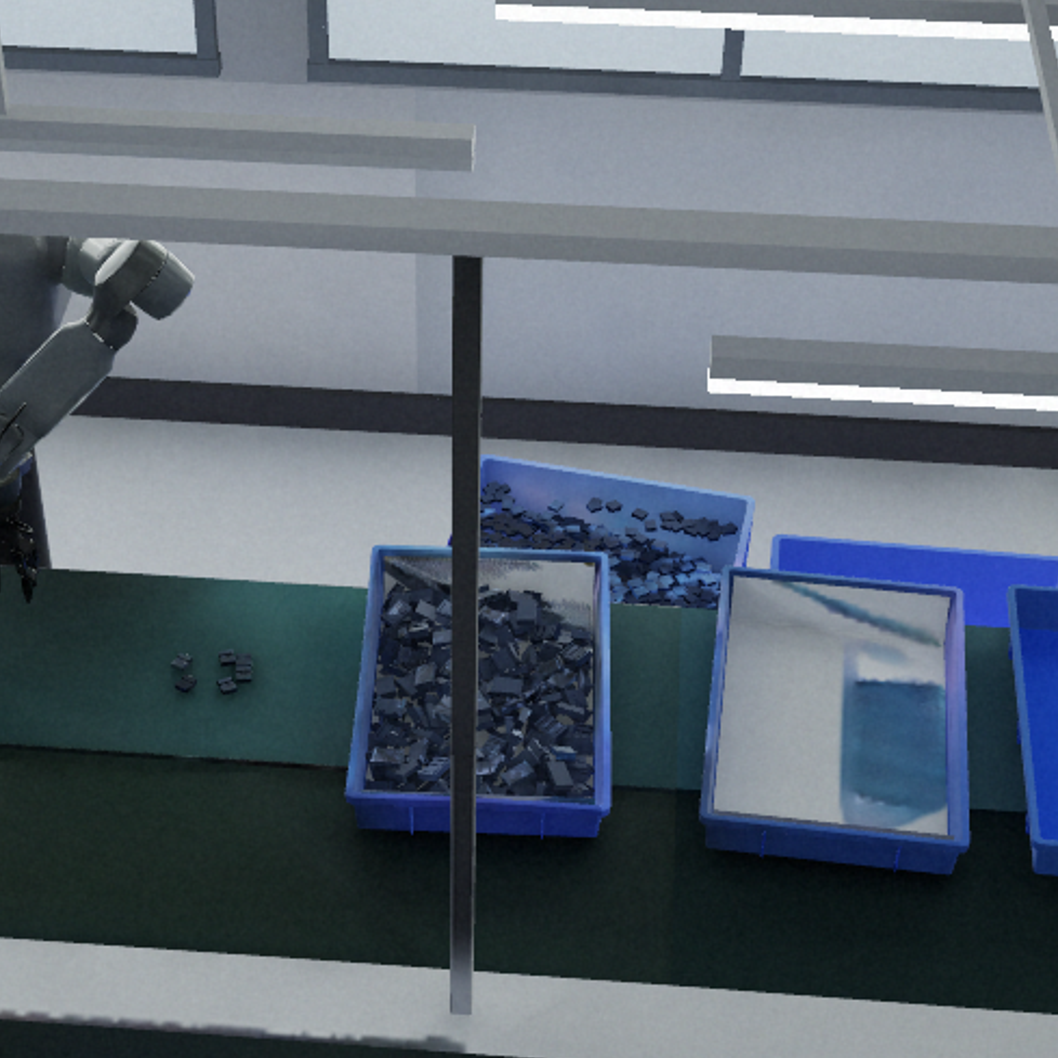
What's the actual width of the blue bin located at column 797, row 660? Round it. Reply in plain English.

The blue bin located at column 797, row 660 measures 38 centimeters across.

